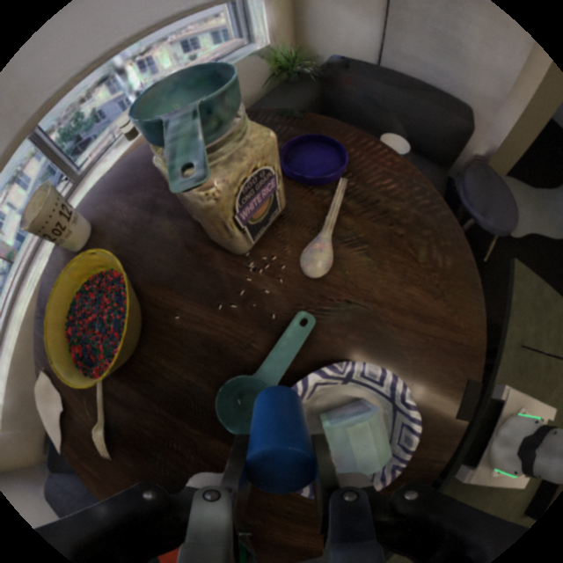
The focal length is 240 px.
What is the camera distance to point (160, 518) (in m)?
0.040

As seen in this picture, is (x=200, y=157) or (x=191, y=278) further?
(x=191, y=278)

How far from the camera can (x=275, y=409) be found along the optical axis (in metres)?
0.103

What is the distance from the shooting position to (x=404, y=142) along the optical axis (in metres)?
1.089

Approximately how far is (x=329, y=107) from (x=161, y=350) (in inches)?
62.94

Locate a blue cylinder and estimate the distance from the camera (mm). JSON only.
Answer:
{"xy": [288, 459], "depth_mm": 73}

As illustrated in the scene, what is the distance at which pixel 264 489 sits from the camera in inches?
2.86

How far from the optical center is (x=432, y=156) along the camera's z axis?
1.116 metres

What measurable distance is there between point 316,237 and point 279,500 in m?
0.317

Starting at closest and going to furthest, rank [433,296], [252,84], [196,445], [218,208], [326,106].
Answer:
[218,208]
[196,445]
[433,296]
[252,84]
[326,106]

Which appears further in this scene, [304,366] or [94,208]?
[94,208]

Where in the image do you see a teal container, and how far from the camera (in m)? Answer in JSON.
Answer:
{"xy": [189, 98], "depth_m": 0.173}

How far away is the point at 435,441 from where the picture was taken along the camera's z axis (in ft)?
0.649

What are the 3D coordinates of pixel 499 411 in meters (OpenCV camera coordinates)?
(0.565, 0.337, 0.378)

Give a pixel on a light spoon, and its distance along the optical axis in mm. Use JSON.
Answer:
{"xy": [318, 250], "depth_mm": 270}

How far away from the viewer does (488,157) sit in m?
1.078

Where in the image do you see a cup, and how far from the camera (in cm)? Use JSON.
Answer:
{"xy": [56, 215], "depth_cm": 24.6}

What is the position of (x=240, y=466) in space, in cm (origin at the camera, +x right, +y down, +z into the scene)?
(-1.5, 6.8, 6.9)

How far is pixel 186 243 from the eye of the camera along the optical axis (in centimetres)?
30.2

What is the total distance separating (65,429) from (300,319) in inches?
16.96

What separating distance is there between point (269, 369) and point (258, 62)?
1.531 meters

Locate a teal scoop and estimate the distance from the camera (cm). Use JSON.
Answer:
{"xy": [237, 409], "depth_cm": 22.8}

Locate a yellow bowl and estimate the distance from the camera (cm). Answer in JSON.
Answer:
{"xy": [73, 284], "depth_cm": 25.7}
